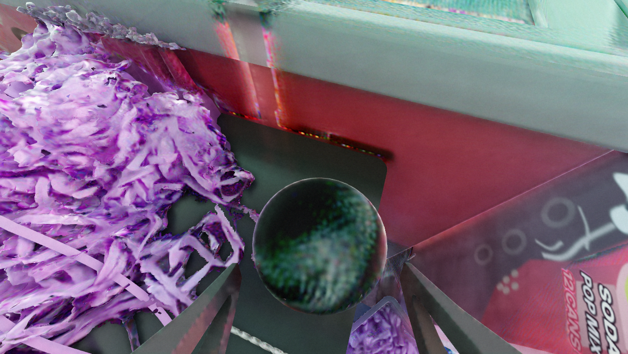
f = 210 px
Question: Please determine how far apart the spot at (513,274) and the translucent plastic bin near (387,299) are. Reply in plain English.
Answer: About 12.4 inches.

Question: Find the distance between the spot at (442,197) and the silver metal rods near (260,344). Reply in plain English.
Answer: It's about 14.5 inches.

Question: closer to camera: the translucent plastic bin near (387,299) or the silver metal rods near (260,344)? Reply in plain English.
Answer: The silver metal rods sits closer.

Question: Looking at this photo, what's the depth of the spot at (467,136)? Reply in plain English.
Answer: 10.5 inches.

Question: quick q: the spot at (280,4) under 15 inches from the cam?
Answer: yep

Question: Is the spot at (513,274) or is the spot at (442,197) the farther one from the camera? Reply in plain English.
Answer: The spot at (442,197) is further.

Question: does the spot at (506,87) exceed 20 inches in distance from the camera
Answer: nope

